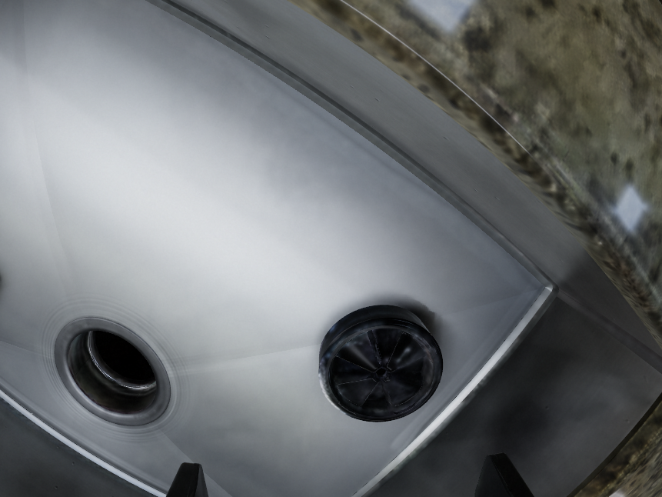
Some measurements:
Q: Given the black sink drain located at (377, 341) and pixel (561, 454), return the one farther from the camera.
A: the black sink drain located at (377, 341)
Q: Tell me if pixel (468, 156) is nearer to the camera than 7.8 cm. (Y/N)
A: N
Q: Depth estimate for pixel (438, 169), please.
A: 20 cm
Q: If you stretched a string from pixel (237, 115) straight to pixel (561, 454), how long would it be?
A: 30 cm
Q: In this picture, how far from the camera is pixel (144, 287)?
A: 25 cm
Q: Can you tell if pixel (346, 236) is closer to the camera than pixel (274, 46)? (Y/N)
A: N
